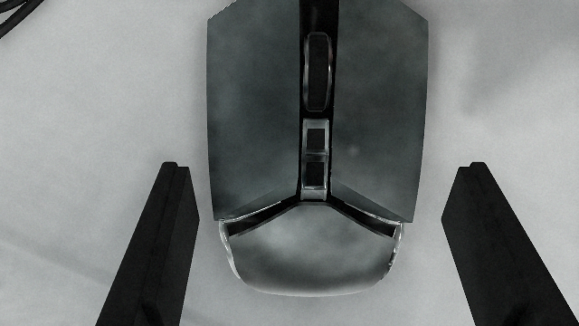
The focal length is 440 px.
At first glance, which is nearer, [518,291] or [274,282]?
[518,291]

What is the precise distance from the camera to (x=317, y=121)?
120 mm

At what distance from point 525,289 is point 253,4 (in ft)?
0.303

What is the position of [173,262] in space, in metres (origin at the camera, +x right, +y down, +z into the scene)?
(-0.027, 0.023, 0.103)

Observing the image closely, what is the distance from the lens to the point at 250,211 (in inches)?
5.40

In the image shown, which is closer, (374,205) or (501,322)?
(501,322)

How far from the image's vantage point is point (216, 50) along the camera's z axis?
0.121 metres

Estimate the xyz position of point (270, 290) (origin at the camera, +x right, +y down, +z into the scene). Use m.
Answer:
(-0.007, 0.046, 0.160)

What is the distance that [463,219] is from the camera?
0.116 meters

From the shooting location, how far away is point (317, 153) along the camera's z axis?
122 mm

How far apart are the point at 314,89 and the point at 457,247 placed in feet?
0.189

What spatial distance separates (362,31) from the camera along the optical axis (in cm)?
11.6

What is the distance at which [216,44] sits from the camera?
0.395 ft

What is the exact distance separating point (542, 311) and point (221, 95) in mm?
91

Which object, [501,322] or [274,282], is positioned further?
[274,282]

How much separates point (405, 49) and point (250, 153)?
0.168ft

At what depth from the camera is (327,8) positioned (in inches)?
4.79
